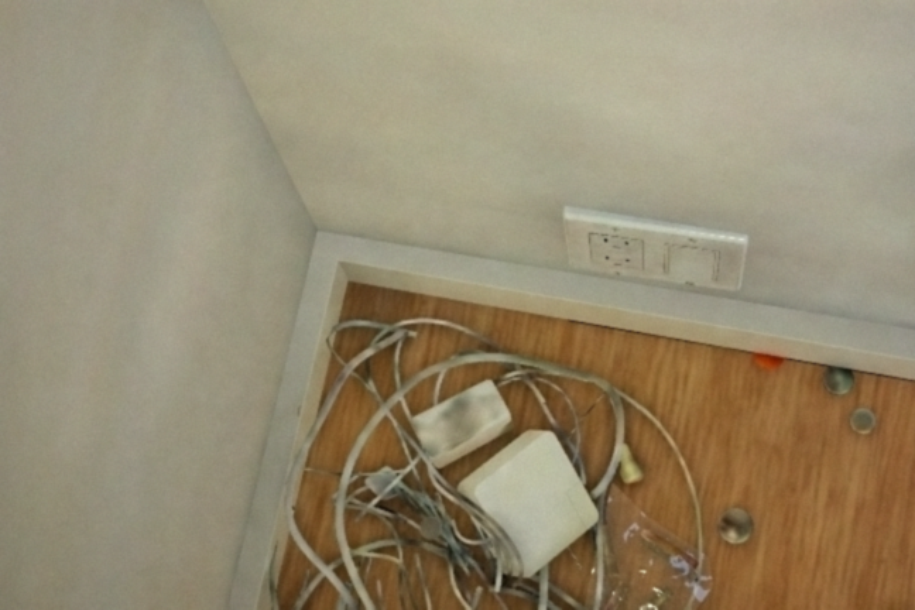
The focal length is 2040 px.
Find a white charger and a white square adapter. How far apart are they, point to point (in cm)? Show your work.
White charger: at (486, 420), depth ≈ 133.4 cm
White square adapter: at (531, 472), depth ≈ 131.6 cm
Difference in the image plane ≈ 4.4 cm
Depth difference = 133.4 − 131.6 = 1.8 cm
Distance = √(difference in the image plane² + depth difference²) = √(4.4² + 1.8²) = 4.8 cm
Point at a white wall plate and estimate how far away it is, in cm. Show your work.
Position in the image: (589, 243)
Edge pixels: (566, 236), (743, 264)
Size in the image = √((743 − 566)² + (264 − 236)²) = 179 px
True size ≈ 10.9 cm
Distance = focal length × true size ÷ size in the image = 2040 × 10.9 ÷ 179 = 124.2 cm
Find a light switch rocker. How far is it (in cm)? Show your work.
Position in the image: (695, 268)
Edge pixels: (669, 262), (712, 268)
Size in the image = √((712 − 669)² + (268 − 262)²) = 43 px
True size ≈ 2.7 cm
Distance = focal length × true size ÷ size in the image = 2040 × 2.7 ÷ 43 = 128.1 cm
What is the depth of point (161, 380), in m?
1.039
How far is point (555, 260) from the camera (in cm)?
132.5
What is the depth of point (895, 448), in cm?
136.6
